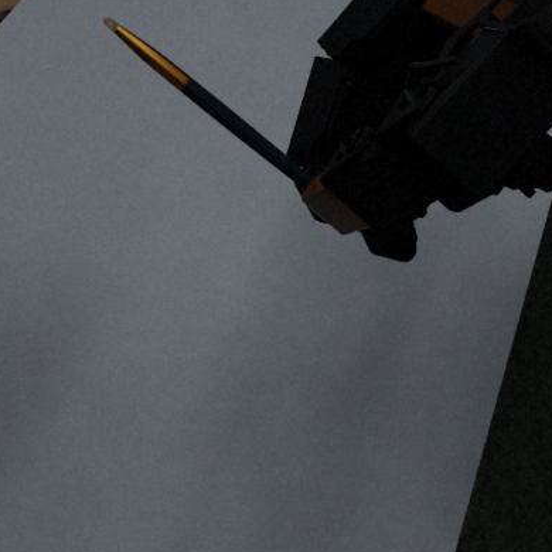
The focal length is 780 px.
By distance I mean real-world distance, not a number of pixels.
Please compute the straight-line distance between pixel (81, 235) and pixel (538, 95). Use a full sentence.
A string stretched from pixel (81, 235) to pixel (538, 95) would measure 39.0 cm.
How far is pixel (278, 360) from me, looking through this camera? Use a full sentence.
The estimated depth of pixel (278, 360) from the camera is 48.9 cm.
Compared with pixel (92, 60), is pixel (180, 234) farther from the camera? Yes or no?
No
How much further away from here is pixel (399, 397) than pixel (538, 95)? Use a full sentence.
Relative to the camera, pixel (399, 397) is deeper than pixel (538, 95) by 22.6 cm.
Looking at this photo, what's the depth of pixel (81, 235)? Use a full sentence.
Pixel (81, 235) has a depth from the camera of 56.1 cm.
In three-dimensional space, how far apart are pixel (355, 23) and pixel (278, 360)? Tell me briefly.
Straight-line distance, pixel (355, 23) to pixel (278, 360): 22.2 cm.
